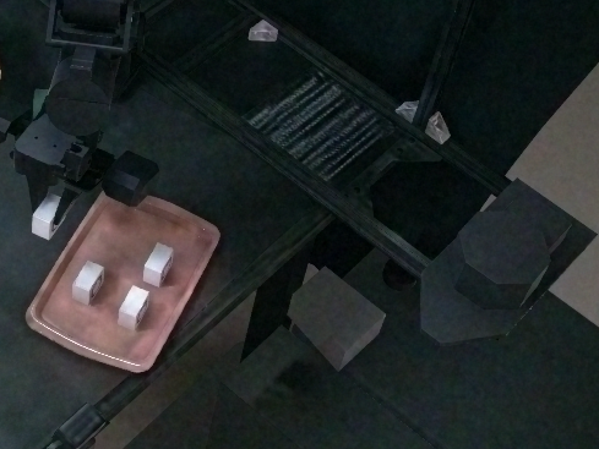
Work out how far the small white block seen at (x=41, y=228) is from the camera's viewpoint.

1.3 metres

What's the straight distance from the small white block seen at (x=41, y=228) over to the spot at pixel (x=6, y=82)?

0.3 metres

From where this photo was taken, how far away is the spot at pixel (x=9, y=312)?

1.4 metres

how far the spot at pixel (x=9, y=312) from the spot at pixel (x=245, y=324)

1.0 metres

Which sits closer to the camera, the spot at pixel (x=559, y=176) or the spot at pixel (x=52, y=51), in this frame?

the spot at pixel (x=52, y=51)

